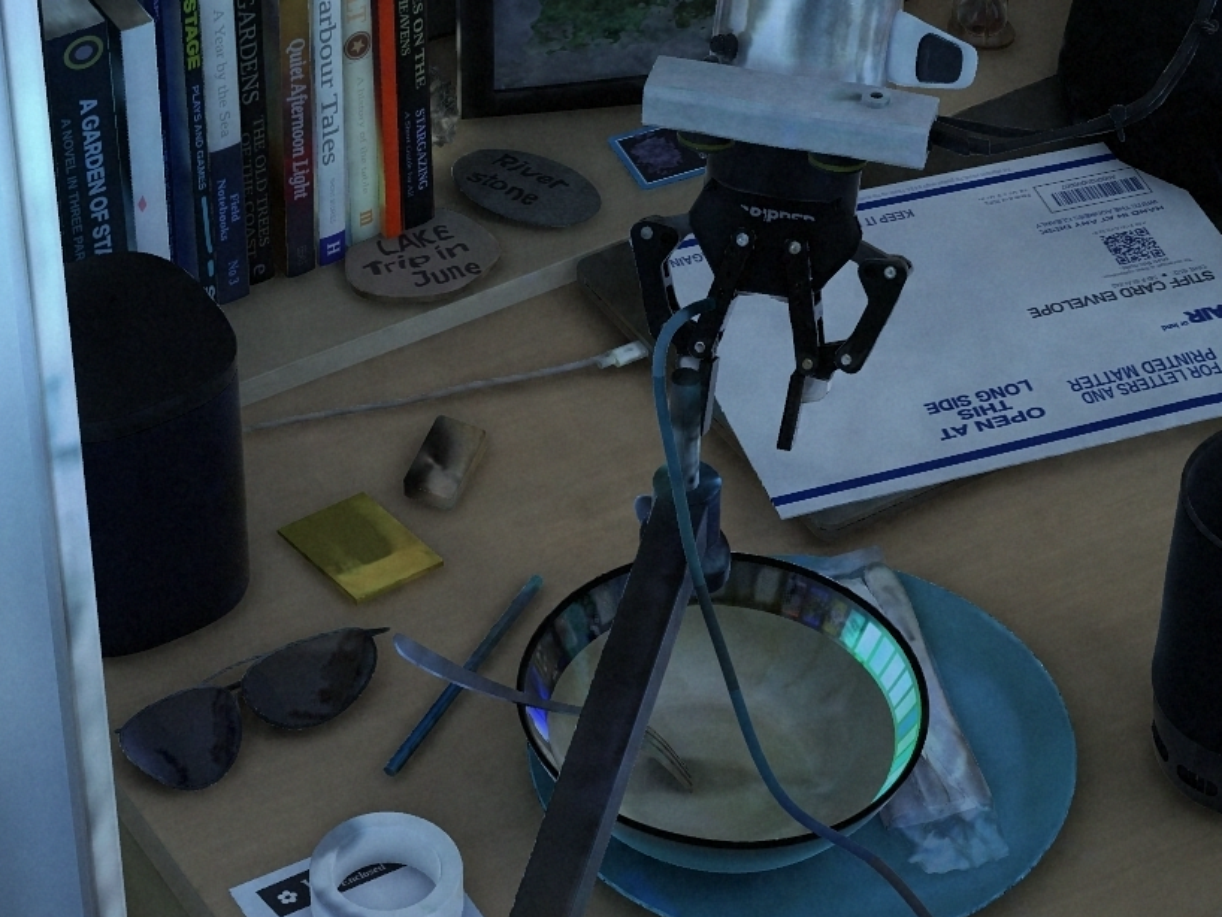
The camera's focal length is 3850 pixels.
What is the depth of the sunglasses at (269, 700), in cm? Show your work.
Actual size ≈ 13.8 cm
Opposite edges: (137, 766), (376, 647)
Size in the image = √((376 − 137)² + (766 − 647)²) = 267 px
Distance from the camera = focal length × actual size ÷ size in the image = 3850 × 13.8 ÷ 267 = 199.0 cm
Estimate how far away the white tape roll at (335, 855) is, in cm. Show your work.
Actual size ≈ 7.2 cm
Opposite edges: (309, 884), (462, 884)
Size in the image = 462 − 309 = 153 px
Distance from the camera = focal length × actual size ÷ size in the image = 3850 × 7.2 ÷ 153 = 181.2 cm
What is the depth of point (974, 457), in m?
2.039
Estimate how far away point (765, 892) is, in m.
1.832
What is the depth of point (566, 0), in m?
2.217
